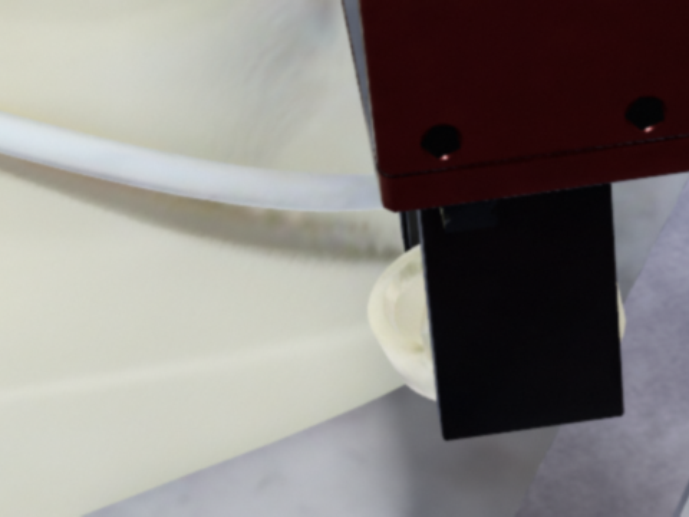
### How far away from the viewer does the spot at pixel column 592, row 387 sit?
51.7 centimetres.

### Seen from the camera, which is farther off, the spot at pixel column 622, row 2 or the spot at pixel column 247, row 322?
The spot at pixel column 247, row 322.

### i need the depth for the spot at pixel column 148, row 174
61.8 centimetres.

